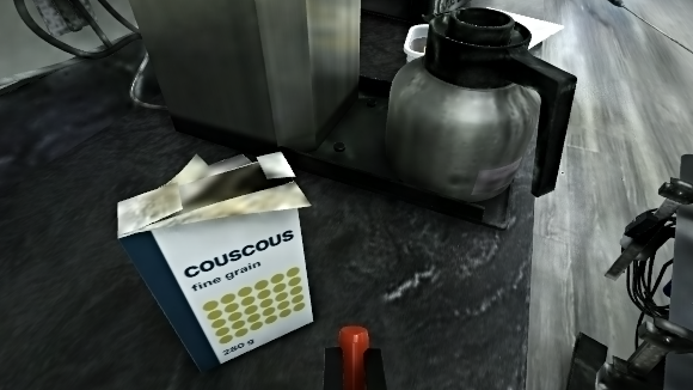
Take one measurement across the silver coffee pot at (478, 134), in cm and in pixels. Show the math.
True span ≈ 16.9 cm
Edges: (390, 90), (567, 126)
Span in pixels = √((567 - 390)² + (126 - 90)²) = 181 px
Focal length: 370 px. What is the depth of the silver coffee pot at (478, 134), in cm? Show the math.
Depth = focal length · true span / span in pixels = 370 · 16.9 / 181 = 34.5 cm
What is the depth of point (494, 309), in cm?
31.9
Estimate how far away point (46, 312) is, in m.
0.327
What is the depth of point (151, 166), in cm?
48.0
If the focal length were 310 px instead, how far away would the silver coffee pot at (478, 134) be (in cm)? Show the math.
Depth = focal length · true span / span in pixels = 310 · 16.9 / 181 = 28.9 cm
